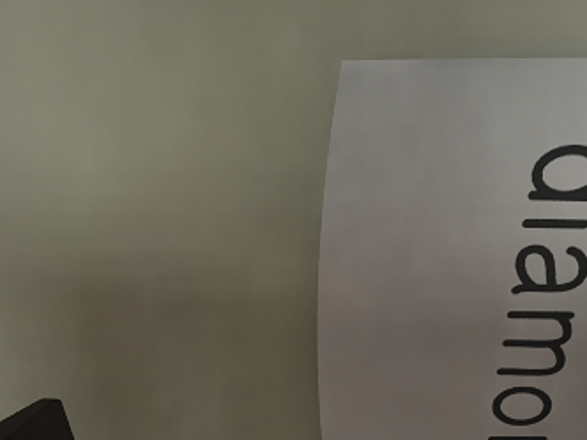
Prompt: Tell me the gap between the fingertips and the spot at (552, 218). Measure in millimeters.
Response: 53 mm.

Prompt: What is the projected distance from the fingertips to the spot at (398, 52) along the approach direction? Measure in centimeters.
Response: 3.4 cm.

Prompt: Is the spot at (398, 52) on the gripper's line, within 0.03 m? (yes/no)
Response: No.

